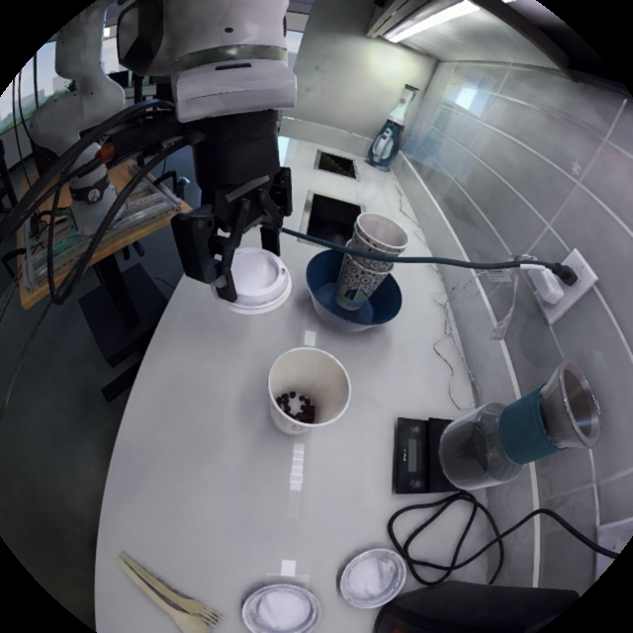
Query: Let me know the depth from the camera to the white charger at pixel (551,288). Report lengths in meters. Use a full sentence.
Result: Measured from the camera, the white charger at pixel (551,288) is 0.278 metres away.
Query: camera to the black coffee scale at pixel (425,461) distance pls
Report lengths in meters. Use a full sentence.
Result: The black coffee scale at pixel (425,461) sits 0.333 metres from the camera.
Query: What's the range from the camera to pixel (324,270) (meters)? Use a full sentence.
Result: Pixel (324,270) appears at a camera distance of 0.496 metres.
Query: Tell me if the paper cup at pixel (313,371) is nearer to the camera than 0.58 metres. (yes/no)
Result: Yes
